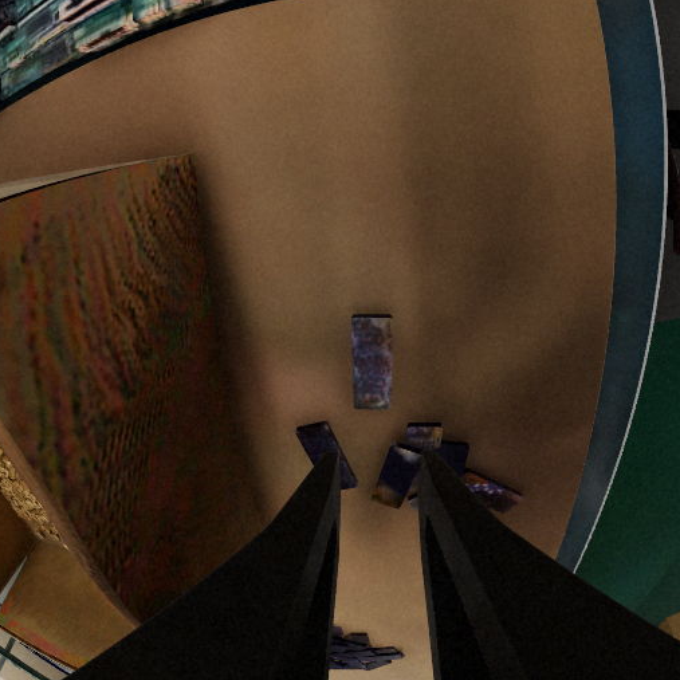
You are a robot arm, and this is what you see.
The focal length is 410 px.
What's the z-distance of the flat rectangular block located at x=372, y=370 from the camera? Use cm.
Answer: 10.5 cm
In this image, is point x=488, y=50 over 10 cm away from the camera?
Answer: no
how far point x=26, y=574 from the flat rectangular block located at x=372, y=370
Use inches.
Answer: 9.9 in
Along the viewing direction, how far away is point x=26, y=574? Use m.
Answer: 0.168 m
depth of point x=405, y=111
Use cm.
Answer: 7.7 cm
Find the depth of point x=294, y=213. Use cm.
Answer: 9.0 cm
